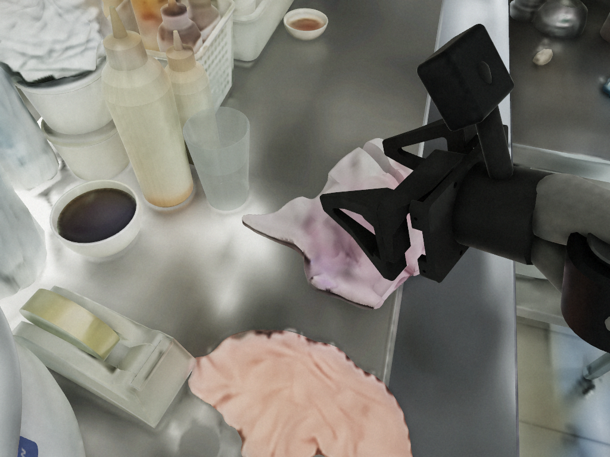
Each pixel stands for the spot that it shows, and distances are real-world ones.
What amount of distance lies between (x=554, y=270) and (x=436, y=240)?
67 mm

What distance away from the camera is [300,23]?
91.9 cm

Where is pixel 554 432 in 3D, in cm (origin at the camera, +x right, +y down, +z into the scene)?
(68.6, 56.2, 124.8)

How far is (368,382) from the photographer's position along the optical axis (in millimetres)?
501

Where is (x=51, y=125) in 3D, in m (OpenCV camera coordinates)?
(-0.342, -0.140, 0.613)

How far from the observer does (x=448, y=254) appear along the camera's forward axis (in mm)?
297

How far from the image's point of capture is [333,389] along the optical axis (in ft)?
1.629

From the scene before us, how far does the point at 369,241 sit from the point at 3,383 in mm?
249

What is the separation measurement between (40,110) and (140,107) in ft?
0.590

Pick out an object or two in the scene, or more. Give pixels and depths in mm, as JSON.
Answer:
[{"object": "cream squeeze bottle", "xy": [145, 137], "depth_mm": 545}, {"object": "tape dispenser", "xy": [87, 342], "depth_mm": 435}]

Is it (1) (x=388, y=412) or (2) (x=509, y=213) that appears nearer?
(2) (x=509, y=213)

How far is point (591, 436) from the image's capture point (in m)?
1.245

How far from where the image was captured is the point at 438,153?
0.975ft

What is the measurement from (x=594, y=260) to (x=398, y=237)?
0.109m

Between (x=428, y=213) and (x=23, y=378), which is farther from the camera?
(x=23, y=378)

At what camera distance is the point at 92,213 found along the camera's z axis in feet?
1.942

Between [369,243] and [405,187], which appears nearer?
[405,187]

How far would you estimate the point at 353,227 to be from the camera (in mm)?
331
